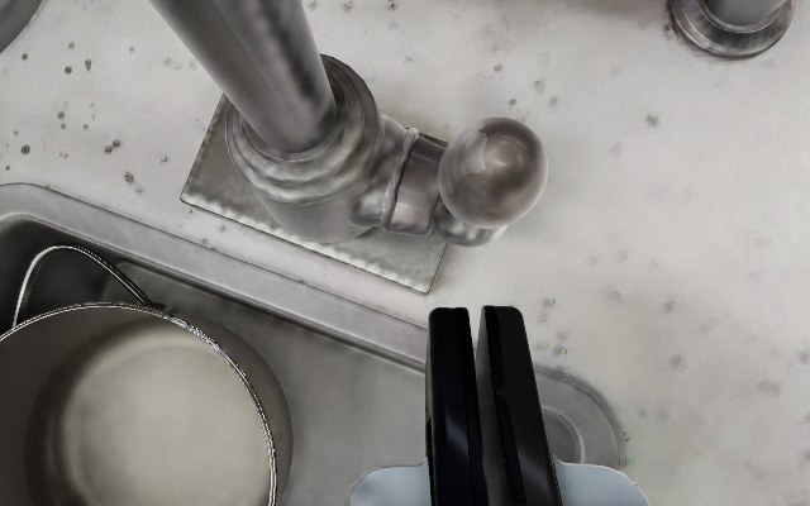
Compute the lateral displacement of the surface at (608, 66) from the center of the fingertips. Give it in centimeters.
Right: 6.3 centimeters.

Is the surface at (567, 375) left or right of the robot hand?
Right.

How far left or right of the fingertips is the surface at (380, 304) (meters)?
Left: 0.021 meters.

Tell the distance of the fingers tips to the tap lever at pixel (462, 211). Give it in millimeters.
24 millimeters.

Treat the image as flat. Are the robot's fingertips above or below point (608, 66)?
Below.

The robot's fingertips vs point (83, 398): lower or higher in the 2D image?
Higher.

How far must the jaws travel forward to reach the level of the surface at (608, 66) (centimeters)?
13.1 centimeters.

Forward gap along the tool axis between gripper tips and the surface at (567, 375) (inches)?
1.8 inches.

